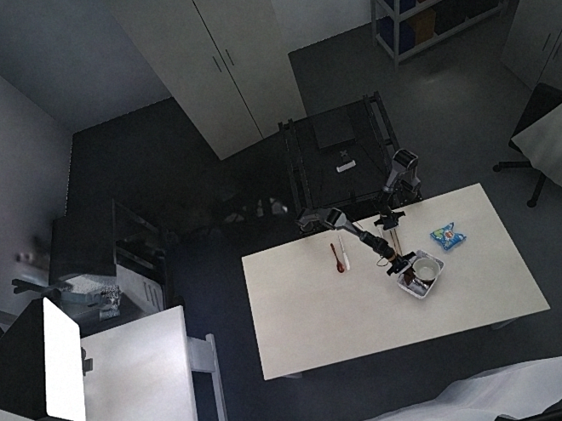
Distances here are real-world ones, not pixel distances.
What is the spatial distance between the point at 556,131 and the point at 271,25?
1.826 m

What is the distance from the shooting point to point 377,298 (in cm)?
197.7

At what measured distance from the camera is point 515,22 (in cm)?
285.9

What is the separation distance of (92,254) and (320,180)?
1615 mm

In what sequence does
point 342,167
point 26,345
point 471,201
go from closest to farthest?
1. point 26,345
2. point 342,167
3. point 471,201

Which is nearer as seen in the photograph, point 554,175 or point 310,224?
point 310,224

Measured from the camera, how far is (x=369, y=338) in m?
1.907

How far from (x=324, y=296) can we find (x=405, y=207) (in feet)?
2.200

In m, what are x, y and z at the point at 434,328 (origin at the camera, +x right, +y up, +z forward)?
(0.742, -0.573, 1.853)

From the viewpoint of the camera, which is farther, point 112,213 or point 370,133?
point 112,213

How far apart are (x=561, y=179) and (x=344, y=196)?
130.6 centimetres

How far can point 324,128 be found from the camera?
2450 mm

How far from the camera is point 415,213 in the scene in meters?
2.119

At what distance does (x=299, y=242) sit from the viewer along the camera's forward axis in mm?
2220

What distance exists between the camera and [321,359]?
192.1 centimetres

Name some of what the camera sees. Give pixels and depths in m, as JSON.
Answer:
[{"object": "bowl", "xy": [425, 269], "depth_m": 1.947}, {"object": "dark box", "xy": [336, 131], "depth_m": 2.416}]

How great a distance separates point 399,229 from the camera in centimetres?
210.2

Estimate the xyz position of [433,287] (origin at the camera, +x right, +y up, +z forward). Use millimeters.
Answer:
(769, -387, 1933)
